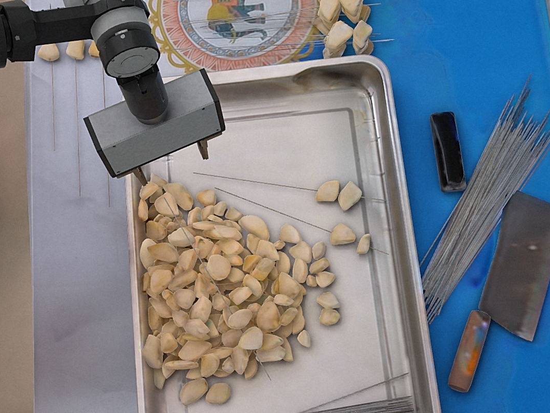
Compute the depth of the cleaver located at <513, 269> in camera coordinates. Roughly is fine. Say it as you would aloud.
five feet

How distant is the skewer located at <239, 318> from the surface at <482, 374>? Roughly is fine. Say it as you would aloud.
one foot

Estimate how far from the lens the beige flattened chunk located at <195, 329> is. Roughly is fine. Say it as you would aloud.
four feet

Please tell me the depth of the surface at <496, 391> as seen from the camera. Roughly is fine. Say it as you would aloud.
five feet

